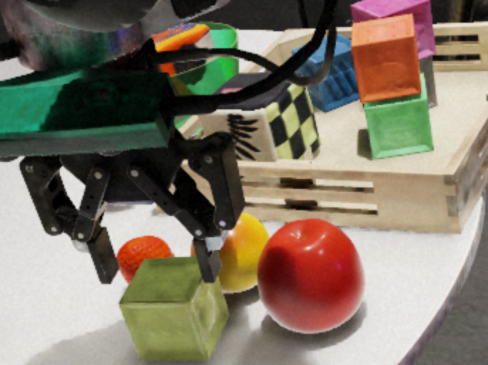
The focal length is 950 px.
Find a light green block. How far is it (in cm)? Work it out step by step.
Position in the image: (161, 317)
Opposite edges: (173, 257), (173, 360)
Apparent size = 360 - 257 = 103 px
Physical size ~ 7.4 cm
Distance = focal length * physical size / apparent size = 950 * 7.4 / 103 = 68.3 cm
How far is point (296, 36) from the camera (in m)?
1.020
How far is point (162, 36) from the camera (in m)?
0.959
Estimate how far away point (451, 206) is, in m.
0.720
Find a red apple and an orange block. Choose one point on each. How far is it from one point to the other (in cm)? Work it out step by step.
Red apple: at (319, 287), depth ~ 63.0 cm
Orange block: at (390, 43), depth ~ 79.8 cm
Offset in the image plane ~ 21.4 cm
Depth offset = 79.8 - 63.0 = 16.8 cm
Straight-line distance = sqrt(offset in the image plane**2 + depth offset**2) = sqrt(21.4**2 + 16.8**2) = 27.2 cm
